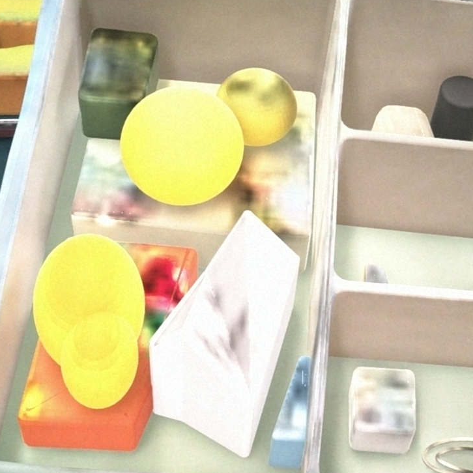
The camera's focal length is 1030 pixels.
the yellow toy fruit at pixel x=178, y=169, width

1.3 inches

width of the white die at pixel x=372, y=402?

0.7 inches

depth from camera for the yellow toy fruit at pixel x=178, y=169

10.6 inches

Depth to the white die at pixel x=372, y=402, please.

10.3 inches

